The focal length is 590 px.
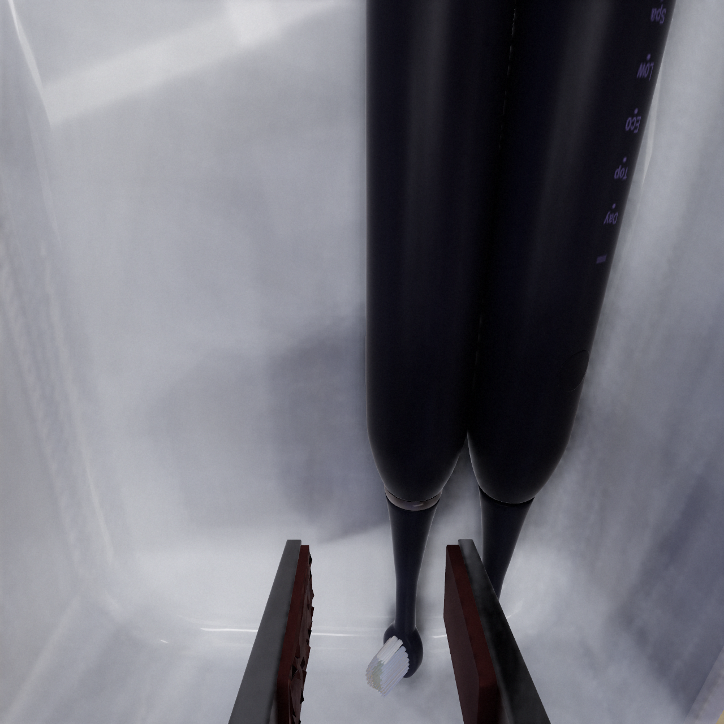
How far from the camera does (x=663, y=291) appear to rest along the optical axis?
0.409 feet

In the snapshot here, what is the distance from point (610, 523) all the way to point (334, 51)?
0.124m

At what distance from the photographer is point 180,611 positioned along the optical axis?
18.8cm

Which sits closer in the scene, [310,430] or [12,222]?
[12,222]

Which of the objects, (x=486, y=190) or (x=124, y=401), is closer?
(x=486, y=190)

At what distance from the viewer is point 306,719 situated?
0.175 metres

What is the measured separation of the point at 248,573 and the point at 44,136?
0.129 m

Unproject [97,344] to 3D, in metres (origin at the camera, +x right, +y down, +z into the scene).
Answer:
(-0.064, -0.004, 0.143)

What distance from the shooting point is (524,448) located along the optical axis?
0.418ft

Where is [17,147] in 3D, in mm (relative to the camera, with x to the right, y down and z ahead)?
(-69, -43, 120)

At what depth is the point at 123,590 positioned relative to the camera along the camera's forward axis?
7.13 inches

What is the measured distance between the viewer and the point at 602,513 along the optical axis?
0.494 ft

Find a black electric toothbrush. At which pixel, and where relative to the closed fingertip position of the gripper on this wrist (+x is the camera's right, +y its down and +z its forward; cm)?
(423,244), offset (0.7, -7.5, -4.0)

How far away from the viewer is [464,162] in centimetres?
10.0

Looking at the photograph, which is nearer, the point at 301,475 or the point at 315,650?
the point at 301,475

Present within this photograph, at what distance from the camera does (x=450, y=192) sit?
102 millimetres

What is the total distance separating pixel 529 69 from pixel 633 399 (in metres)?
0.077

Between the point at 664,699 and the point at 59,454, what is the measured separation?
0.151m
